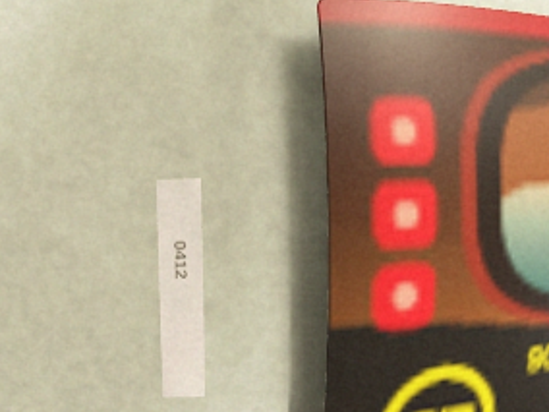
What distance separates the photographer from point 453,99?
13.5cm

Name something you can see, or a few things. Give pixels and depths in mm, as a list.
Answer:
- white printed label (178,329): 144 mm

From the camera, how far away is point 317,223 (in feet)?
0.489

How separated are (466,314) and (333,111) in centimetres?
6.5

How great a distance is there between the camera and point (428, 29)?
0.133m

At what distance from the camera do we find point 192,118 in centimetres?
14.2

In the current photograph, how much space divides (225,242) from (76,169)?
45 mm

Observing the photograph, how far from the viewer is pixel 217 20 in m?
0.142

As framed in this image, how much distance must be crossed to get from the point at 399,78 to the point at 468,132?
0.024 metres

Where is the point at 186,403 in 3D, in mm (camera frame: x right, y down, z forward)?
(-24, 57, 146)

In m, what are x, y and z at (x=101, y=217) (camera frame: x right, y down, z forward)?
(-0.047, 0.003, 0.140)

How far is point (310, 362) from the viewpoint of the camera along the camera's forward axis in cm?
15.1

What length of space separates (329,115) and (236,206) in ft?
0.119

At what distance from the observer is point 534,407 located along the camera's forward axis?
14.4cm

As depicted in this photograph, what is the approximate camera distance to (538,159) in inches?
5.50
